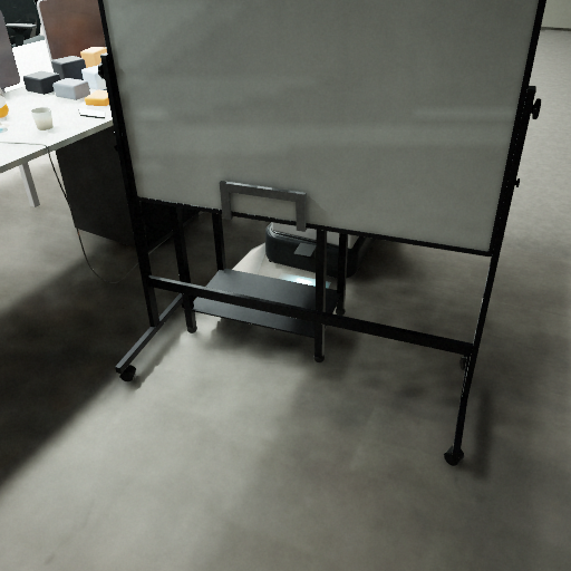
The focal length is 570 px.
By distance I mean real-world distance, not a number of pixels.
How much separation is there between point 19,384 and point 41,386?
3.53 inches

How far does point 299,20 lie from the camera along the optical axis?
1.488 m

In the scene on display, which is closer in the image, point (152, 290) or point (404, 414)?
point (404, 414)

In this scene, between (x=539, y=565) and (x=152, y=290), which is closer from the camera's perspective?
(x=539, y=565)

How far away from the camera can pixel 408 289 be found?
265.7 cm

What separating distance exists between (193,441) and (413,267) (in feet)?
4.602

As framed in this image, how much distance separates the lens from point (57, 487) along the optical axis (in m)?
1.841

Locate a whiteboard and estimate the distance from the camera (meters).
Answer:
(418, 94), 1.483 meters

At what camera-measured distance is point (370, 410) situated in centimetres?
206.3

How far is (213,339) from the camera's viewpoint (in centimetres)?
239.8

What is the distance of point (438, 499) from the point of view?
176.9 centimetres

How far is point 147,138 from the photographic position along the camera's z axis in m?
1.860

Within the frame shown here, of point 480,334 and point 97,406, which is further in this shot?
point 97,406

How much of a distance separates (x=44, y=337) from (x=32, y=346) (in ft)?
0.199

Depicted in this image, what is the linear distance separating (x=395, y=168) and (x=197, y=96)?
629 millimetres

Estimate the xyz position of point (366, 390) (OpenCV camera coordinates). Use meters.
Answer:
(0.303, 0.394, 2.143)

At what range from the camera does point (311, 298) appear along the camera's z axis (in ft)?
7.883

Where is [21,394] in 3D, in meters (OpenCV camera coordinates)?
(-0.979, 0.403, 2.172)
